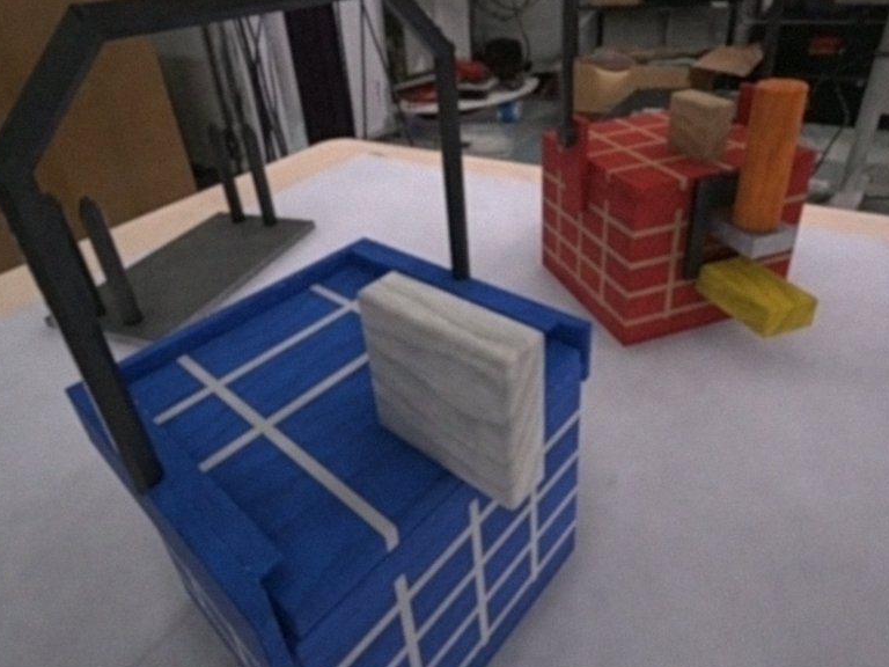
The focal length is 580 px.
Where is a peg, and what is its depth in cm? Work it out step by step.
Position in the image: (768, 185)
Edge pixels: (753, 229), (783, 79)
Apparent span = √((783 - 753)² + (229 - 79)²) = 153 px
Real span ≈ 4.5 cm
Depth = focal length × real span / apparent span = 580 × 4.5 / 153 = 17.1 cm
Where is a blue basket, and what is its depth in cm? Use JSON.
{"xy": [377, 640], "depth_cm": 9.0}
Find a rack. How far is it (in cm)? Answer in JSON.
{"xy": [219, 248], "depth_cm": 31.3}
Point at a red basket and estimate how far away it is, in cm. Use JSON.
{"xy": [662, 273], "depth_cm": 20.5}
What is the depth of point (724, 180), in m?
0.189
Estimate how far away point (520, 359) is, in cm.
7.4
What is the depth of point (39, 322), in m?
0.273
